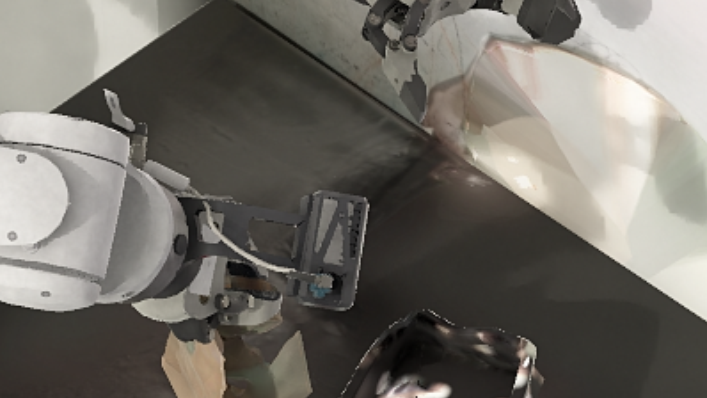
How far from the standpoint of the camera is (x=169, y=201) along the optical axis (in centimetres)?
153.7

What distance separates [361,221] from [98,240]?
7.06 inches

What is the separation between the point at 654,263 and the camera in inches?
81.37

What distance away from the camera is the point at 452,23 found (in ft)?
6.829

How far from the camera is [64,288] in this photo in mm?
1444

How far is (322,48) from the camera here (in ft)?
7.323

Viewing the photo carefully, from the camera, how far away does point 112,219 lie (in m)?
1.469

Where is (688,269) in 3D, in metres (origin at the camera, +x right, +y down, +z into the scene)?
(0.262, 0.055, 2.039)

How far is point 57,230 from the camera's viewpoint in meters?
1.441

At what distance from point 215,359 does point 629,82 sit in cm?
41.8

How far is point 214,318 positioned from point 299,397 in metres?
0.174

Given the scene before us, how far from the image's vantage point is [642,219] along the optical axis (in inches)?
80.56

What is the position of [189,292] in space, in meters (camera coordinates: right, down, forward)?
(-0.099, 0.056, 1.589)

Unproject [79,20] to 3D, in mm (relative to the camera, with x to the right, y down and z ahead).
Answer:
(-260, -170, 2499)

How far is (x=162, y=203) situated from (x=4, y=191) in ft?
0.408

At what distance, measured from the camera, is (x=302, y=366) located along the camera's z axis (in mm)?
1774
